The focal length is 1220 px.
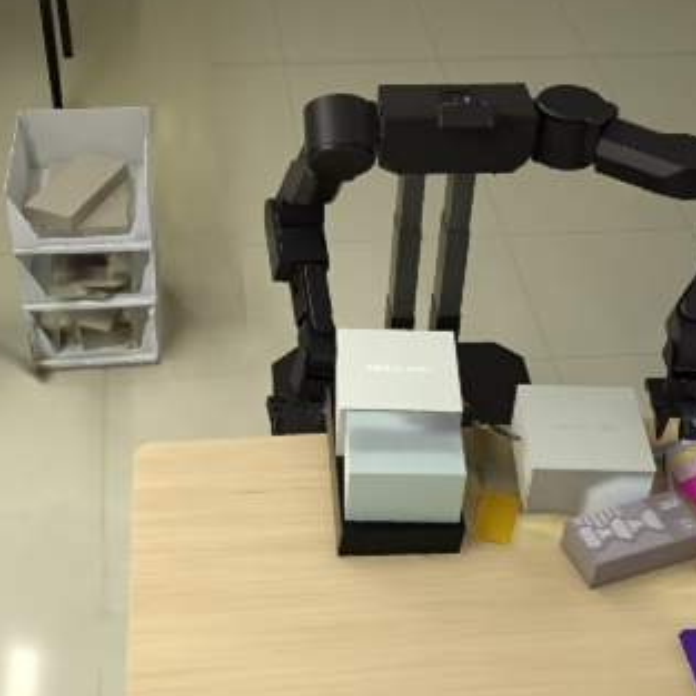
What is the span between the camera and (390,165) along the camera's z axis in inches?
82.77

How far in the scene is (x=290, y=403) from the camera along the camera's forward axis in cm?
229.7

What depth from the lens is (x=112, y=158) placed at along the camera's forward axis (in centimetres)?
318.4

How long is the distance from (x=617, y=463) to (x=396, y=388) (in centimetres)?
35.4

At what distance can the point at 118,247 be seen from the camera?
3006 millimetres

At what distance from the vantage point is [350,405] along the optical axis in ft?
6.113

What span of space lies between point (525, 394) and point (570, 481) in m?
0.175

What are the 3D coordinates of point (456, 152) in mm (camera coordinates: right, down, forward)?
(185, -334, 2098)

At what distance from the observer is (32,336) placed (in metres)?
3.158

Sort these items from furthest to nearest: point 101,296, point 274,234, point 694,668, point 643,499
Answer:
point 101,296, point 274,234, point 643,499, point 694,668

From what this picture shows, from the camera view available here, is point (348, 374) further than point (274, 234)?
No

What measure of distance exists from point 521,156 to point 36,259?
1.620 meters

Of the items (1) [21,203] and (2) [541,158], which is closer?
(2) [541,158]

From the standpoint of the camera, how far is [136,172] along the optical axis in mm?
3290

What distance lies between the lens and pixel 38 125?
3.207 metres

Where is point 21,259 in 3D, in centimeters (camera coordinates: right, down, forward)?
(-82.6, -22.5, 307.4)

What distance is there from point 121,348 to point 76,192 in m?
0.451
